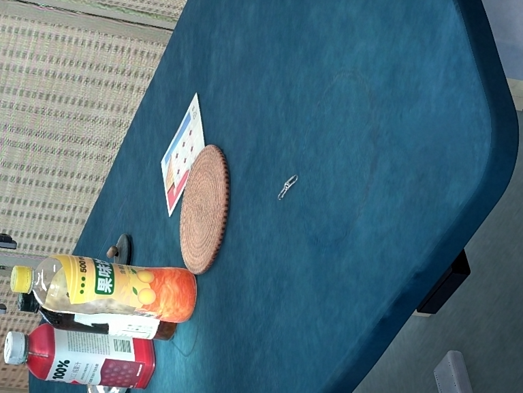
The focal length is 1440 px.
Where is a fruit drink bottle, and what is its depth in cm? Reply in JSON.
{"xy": [90, 294], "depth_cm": 166.4}
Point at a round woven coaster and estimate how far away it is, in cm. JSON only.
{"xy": [201, 254], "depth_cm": 170.2}
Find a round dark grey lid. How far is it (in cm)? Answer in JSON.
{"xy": [121, 252], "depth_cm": 199.7}
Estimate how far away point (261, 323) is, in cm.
151.9
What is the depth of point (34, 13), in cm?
218.7
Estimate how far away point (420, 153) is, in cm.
123.0
